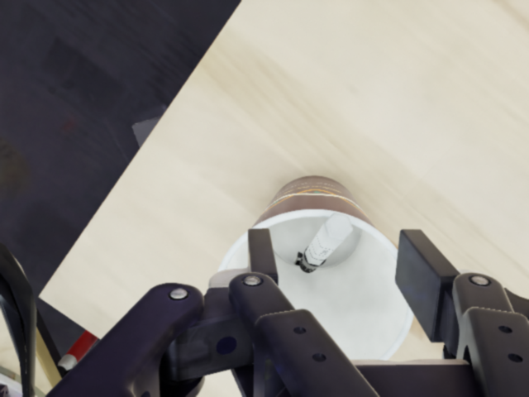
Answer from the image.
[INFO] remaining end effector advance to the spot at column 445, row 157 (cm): 12.6
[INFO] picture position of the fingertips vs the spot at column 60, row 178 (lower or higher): lower
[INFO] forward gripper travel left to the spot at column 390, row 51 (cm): 13.2
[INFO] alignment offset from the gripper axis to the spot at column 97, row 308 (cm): left: 13.9, down: 11.6
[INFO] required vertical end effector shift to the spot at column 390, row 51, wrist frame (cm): up: 6.4
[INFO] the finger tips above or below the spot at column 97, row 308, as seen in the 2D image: above
